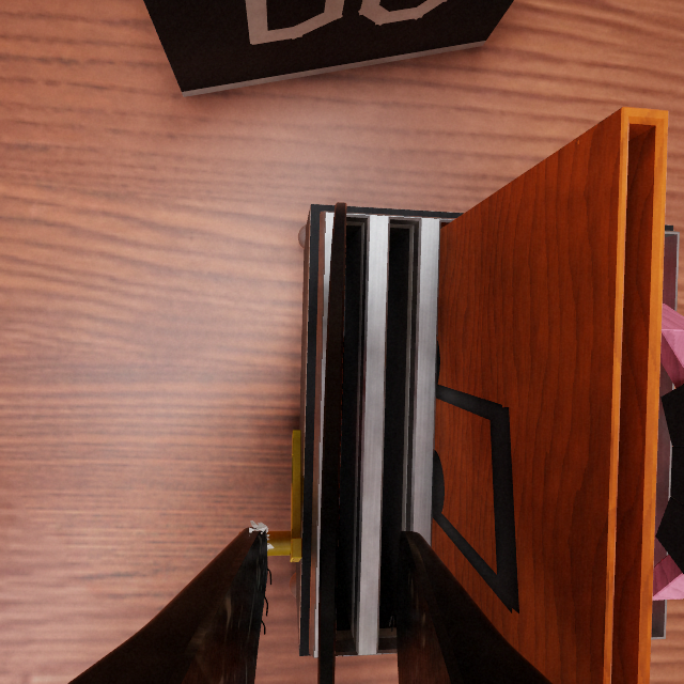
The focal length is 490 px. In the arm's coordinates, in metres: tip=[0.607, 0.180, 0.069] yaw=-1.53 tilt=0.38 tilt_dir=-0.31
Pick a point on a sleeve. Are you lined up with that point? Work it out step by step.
Sleeve: at (507, 532)
Where the gripper would land: (324, 525)
Error right in the image ≈ 0.043 m
Error up in the image ≈ -0.004 m
Image right, in the arm's axes = (cos(yaw), sin(yaw)) = (cos(-1.53), sin(-1.53)) = (0.041, -0.999)
Image up, in the arm's axes = (-sin(yaw), cos(yaw)) = (0.999, 0.041)
Move = error right × image right + error up × image up = 0.043 × (0.041, -0.999) + (-0.004) × (0.999, 0.041) = (-0.002, -0.043) m
Target = tip + move = (0.607, 0.180) + (-0.002, -0.043) = (0.605, 0.137) m
Distance to move = √((-0.002)² + (-0.043)²) = 0.043 m
Lined up (within 0.02 m)? 0.043 ≥ 0.02, so no
